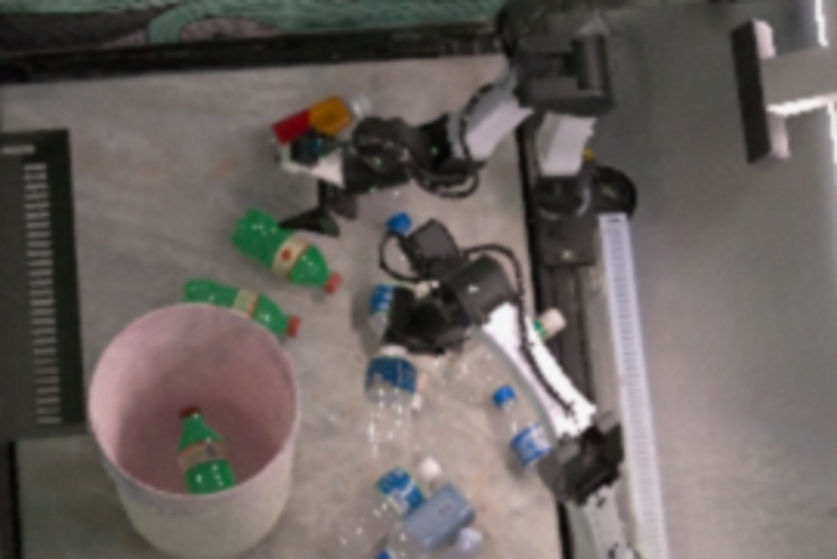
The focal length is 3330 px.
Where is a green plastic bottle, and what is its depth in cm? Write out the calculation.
Location: (285, 254)
Opposite edges: (237, 222), (326, 278)
Apparent size = √((326 - 237)² + (278 - 222)²) = 105 px
Actual size ≈ 14.1 cm
Distance = focal length · actual size / apparent size = 3330 · 14.1 / 105 = 447.2 cm
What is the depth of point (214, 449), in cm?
433.7
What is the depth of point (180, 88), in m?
4.59
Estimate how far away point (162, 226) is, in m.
4.51
